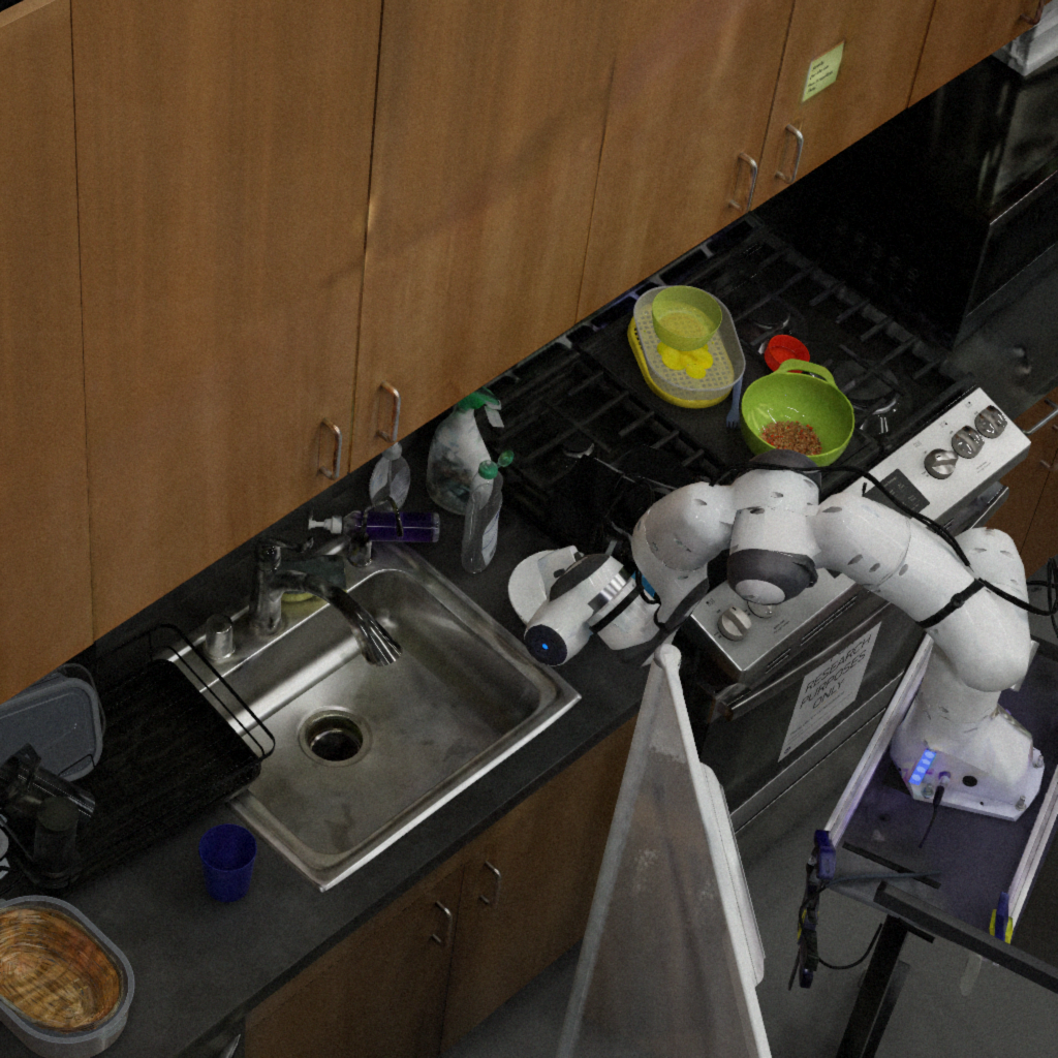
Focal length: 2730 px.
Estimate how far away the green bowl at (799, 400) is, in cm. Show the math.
Actual size ≈ 18.5 cm
Opposite edges: (741, 401), (854, 421)
Apparent size = √((854 − 741)² + (421 − 401)²) = 115 px
Distance = focal length × actual size ÷ apparent size = 2730 × 18.5 ÷ 115 = 439.2 cm
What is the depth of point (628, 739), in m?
4.387
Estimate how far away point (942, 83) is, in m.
4.481
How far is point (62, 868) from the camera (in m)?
3.841
